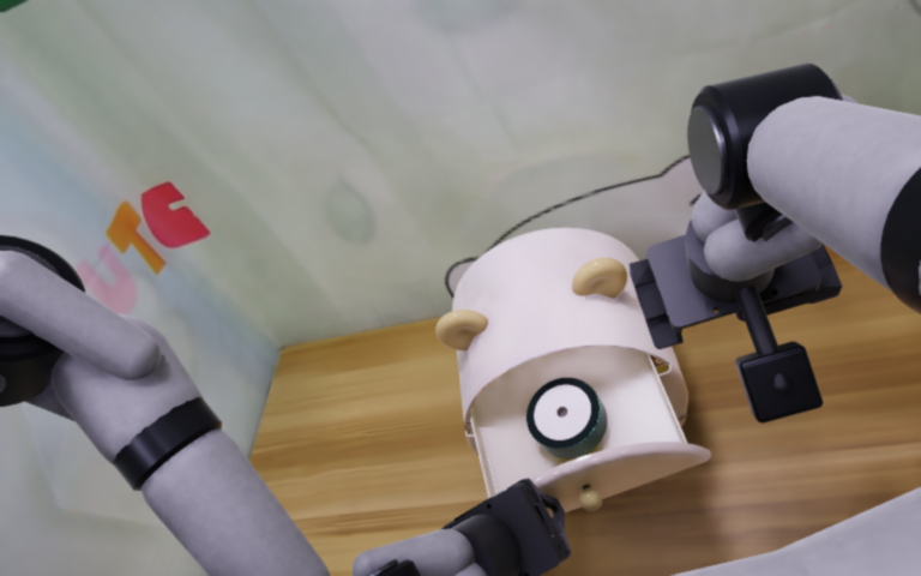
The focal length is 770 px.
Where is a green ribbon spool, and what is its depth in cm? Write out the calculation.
Location: (564, 425)
Edge pixels: (538, 388), (595, 446)
Size in pixels = √((595 − 538)² + (446 − 388)²) = 81 px
Real size ≈ 7.6 cm
Depth = focal length × real size / size in pixels = 770 × 7.6 / 81 = 72.2 cm
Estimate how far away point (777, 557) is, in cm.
14.4
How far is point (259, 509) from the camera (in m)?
0.454
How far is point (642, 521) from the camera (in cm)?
82.9
